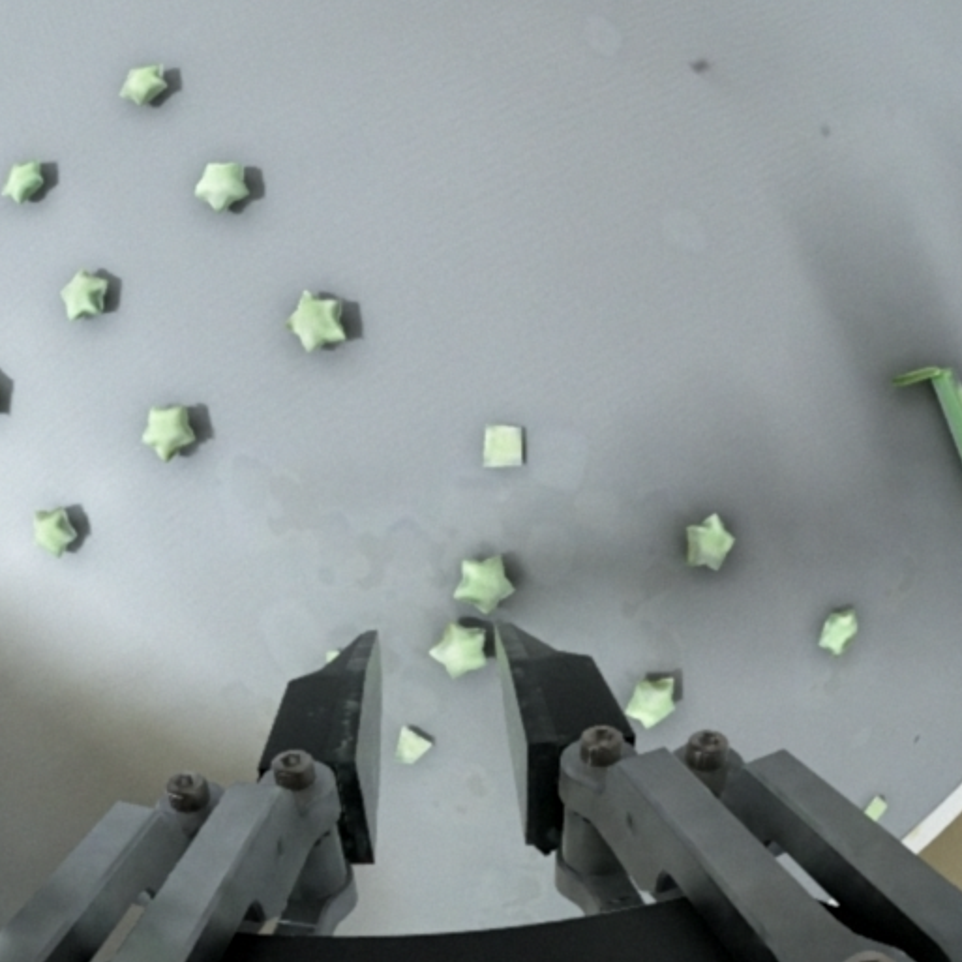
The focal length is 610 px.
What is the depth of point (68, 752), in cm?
17.7
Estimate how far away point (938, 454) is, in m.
0.154
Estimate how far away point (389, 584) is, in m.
0.166
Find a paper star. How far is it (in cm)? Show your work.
Location: (323, 323)
Edge pixels: (290, 316), (343, 331)
Apparent span = √((343 − 290)² + (331 − 316)²) = 55 px
Actual span ≈ 1.4 cm
Depth = focal length × actual span ÷ apparent span = 610 × 1.4 ÷ 55 = 15.5 cm
